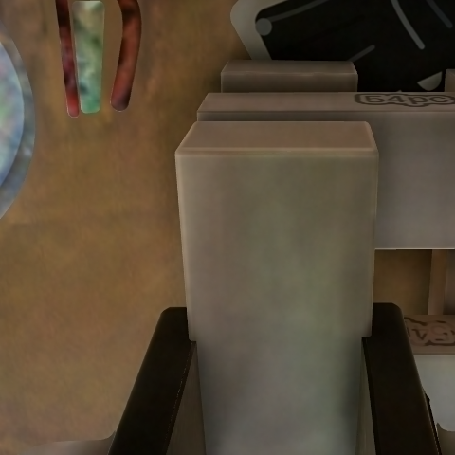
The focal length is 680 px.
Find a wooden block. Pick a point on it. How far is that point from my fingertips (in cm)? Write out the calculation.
Where the fingertips would meet: at (283, 363), depth ≈ 10.6 cm
Wooden block: at (283, 225), depth ≈ 8.4 cm
Forward = object depth - fingertip depth = 8.4 - 10.6 = -2.2 cm
Right of the fingertips ≈ 0.1 cm
Down from the fingertips ≈ -2.1 cm
Distance = √(forward² + right² + down²) = √((-2.2)² + 0.1² + (-2.1)²) = 3.0 cm
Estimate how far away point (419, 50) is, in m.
0.135
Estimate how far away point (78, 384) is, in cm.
16.4
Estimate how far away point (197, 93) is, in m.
0.138
